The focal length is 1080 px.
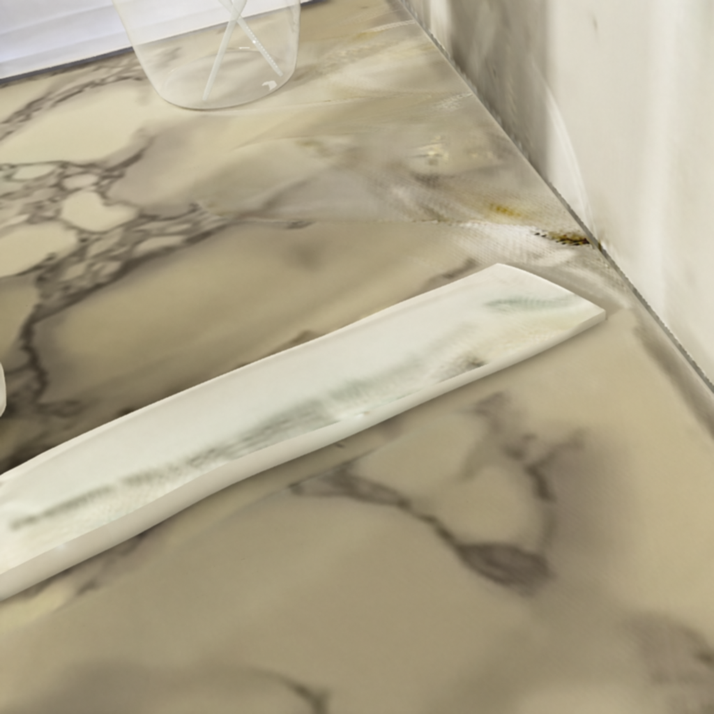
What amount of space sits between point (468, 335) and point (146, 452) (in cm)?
6.9

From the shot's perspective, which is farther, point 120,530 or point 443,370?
point 443,370

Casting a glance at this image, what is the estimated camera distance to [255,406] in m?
0.21

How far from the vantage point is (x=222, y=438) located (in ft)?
0.67

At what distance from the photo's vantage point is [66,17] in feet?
1.27

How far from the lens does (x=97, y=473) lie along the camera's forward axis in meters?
0.20

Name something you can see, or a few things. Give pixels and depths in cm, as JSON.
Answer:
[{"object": "long white packet", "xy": [342, 371], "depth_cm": 21.4}]

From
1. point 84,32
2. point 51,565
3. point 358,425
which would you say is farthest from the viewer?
point 84,32

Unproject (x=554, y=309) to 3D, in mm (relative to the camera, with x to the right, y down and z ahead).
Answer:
(42, -10, 228)

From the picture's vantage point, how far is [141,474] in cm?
19.8

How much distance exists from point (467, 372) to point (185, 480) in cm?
6.0

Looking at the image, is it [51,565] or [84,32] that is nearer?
[51,565]

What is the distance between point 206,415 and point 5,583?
0.05 meters

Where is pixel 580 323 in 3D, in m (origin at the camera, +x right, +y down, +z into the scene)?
(0.047, -0.007, 0.226)

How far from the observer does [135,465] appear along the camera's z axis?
7.84 inches

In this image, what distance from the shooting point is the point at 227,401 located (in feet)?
0.69

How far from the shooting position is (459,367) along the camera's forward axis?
21.7 cm
